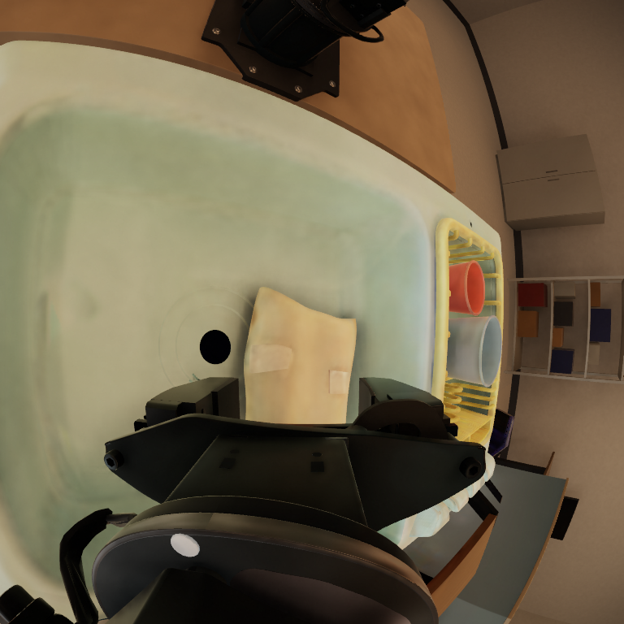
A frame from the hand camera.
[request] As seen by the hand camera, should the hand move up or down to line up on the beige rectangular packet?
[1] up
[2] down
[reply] 1
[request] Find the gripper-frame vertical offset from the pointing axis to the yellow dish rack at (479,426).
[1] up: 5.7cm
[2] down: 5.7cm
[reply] 2
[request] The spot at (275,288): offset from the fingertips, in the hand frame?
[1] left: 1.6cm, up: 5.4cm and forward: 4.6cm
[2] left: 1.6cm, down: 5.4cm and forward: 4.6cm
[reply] 1
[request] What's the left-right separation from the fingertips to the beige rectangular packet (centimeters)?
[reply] Left: 0.6cm.
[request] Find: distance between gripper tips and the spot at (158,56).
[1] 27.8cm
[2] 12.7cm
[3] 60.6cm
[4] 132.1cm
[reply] 1
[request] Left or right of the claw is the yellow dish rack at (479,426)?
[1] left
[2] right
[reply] 2
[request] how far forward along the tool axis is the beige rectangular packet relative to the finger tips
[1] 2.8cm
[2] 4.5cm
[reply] 1
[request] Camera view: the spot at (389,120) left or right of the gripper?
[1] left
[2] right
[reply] 2
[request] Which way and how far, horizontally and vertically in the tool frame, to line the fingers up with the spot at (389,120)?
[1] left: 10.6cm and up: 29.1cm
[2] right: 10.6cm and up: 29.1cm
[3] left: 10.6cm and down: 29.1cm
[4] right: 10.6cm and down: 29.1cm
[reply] 2
